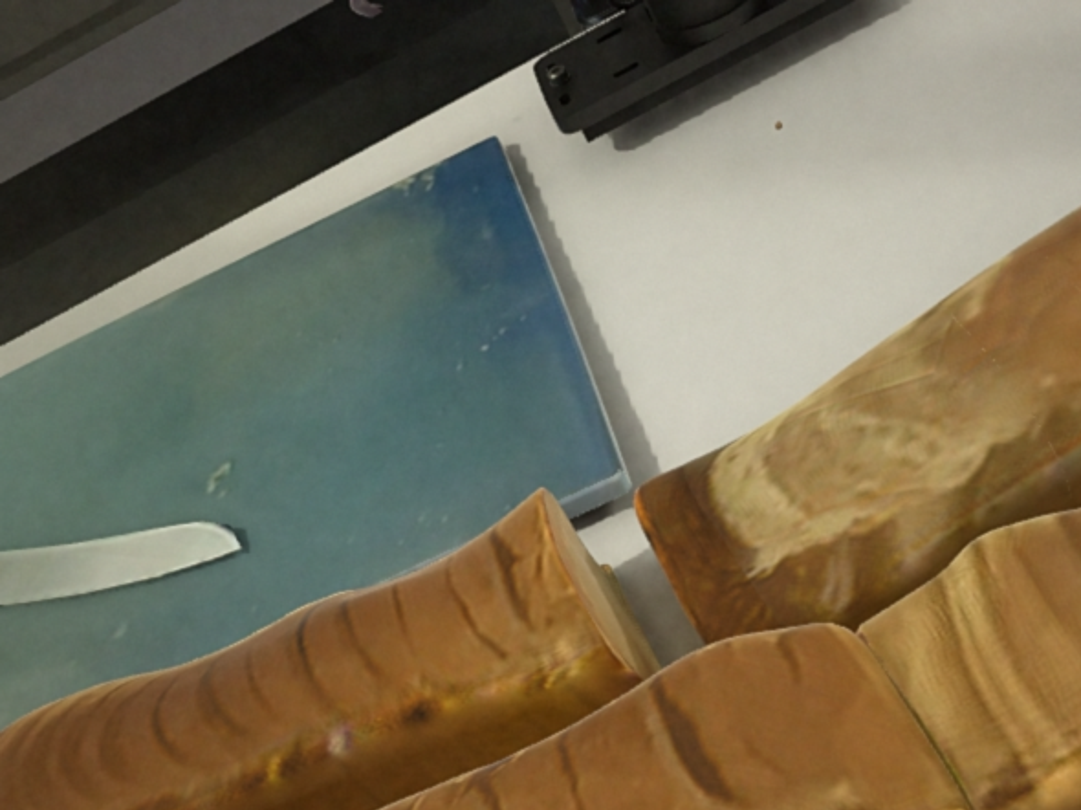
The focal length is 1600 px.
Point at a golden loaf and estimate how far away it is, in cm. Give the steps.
Location: (678, 523)
Endpoints: (669, 580), (727, 546)
Size in the image = √((727 - 669)² + (580 - 546)²) = 67 px
Actual size ≈ 2.4 cm
Distance = focal length × actual size / size in the image = 1600 × 2.4 / 67 = 57.3 cm
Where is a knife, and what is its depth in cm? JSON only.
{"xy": [35, 576], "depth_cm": 77.0}
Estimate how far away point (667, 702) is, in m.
0.48
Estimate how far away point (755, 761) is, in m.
0.46
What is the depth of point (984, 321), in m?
0.54
